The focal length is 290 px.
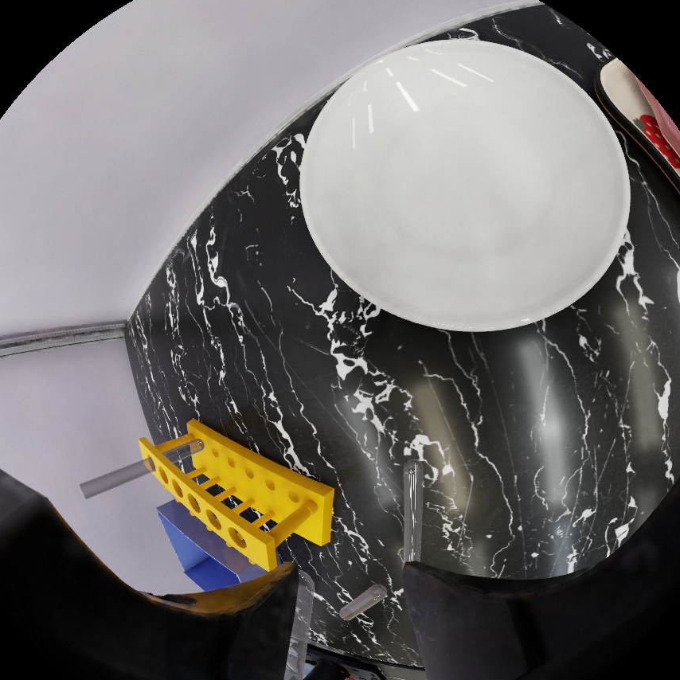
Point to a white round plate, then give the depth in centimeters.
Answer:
(503, 192), 14.4 centimeters

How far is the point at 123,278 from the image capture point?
15.81 inches

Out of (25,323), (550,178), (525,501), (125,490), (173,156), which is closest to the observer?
(550,178)

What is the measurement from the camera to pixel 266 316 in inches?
10.25

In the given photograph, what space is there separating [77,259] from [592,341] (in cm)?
58.9

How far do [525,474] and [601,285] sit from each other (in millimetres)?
138

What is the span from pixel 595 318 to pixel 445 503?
17.3 cm

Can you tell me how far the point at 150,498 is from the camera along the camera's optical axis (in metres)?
0.448

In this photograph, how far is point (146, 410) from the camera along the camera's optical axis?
0.459 m

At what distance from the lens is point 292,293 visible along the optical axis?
24.2cm

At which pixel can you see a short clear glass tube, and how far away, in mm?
(365, 599), 212 mm

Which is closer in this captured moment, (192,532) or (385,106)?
(385,106)

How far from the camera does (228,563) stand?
0.831 feet

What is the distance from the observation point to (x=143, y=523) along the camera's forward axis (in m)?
0.407

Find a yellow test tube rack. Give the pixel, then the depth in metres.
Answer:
[306,495], 0.240 metres

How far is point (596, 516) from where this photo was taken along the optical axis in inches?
4.77

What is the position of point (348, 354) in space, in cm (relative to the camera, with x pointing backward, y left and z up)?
(-22.0, -0.6, -1.1)

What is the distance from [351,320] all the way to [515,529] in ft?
0.698

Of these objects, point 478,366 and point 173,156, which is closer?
point 478,366

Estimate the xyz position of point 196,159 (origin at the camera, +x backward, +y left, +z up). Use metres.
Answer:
(-0.269, 0.172, 0.223)
